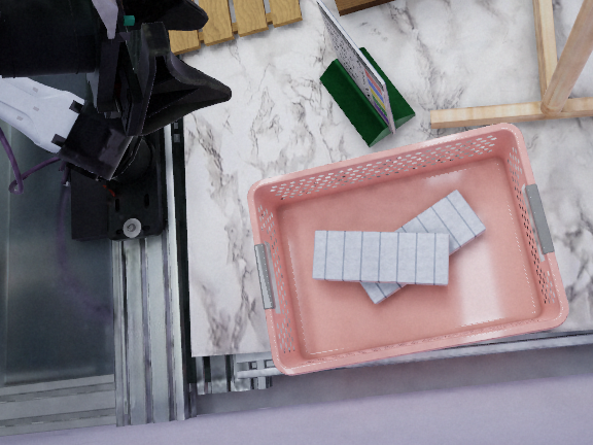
- Now find how far the holder seen at (362, 113) is from the list seen at (352, 65).
[A] 0.166 meters
[B] 0.073 meters
[C] 0.252 meters
[D] 0.110 meters
- B
- From where this photo was taken, how far away is the pink basket seen at (507, 271)?
[A] 2.741 meters
[B] 0.318 meters
[C] 0.653 meters
[D] 1.337 meters
- C
- For this image, is the camera closer to the wooden rack seen at (580, 45) or not, when compared with pixel (415, 90)?
[A] Yes
[B] No
- A
- How distant is the pink basket seen at (507, 271) from the wooden rack seen at (580, 45)?
[A] 0.180 meters
[B] 0.371 meters
[C] 0.258 meters
- C
- From where this photo was taken, how far away is the list seen at (352, 65)?
[A] 0.650 meters
[B] 1.388 meters
[C] 0.950 meters
[D] 0.445 meters
- A
- depth from camera for pixel (284, 126)
[A] 0.410 meters
[B] 0.225 meters
[C] 0.750 meters
- C
- Which of the holder seen at (362, 113) or pixel (489, 338) is the shorter distance from the camera?
[A] pixel (489, 338)
[B] the holder seen at (362, 113)
- A
- I'm trying to tell which is farther from the camera, pixel (197, 7) or pixel (405, 378).
[A] pixel (197, 7)
[B] pixel (405, 378)
- B
